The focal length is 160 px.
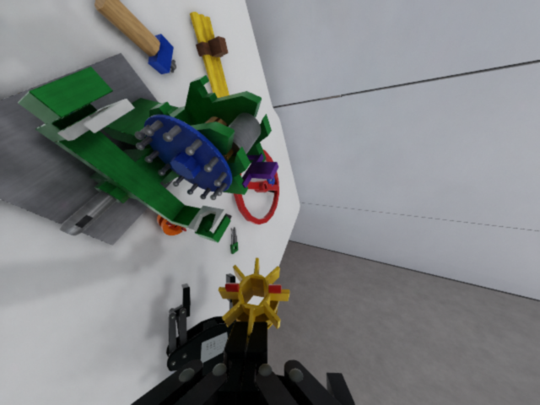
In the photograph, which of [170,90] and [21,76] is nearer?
[21,76]

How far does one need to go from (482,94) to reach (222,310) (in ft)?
2.072

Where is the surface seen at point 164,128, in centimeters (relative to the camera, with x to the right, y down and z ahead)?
(-6.7, -4.7, 10.4)

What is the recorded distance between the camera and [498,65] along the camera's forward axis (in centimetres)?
25.8

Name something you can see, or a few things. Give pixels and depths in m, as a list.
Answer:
- handle [149, 42]: 0.161 m
- blue pegged disc [163, 131]: 0.107 m
- flywheel [266, 186]: 0.380 m
- pinion [277, 294]: 0.085 m
- sheaf [207, 45]: 0.222 m

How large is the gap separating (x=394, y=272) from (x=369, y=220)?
382mm

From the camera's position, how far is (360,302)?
2.510ft

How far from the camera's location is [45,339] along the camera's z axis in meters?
0.137

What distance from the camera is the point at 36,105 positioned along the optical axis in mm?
63

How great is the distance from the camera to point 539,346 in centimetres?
55.1

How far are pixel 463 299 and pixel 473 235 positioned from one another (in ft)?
1.217

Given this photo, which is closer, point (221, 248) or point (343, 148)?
point (221, 248)

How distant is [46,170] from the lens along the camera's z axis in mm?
121

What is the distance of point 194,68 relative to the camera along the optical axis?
0.733 feet

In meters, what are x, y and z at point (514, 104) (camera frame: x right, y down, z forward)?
(0.423, -0.170, 0.281)

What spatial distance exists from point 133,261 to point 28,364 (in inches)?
3.61

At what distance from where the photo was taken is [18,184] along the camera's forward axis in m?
0.111
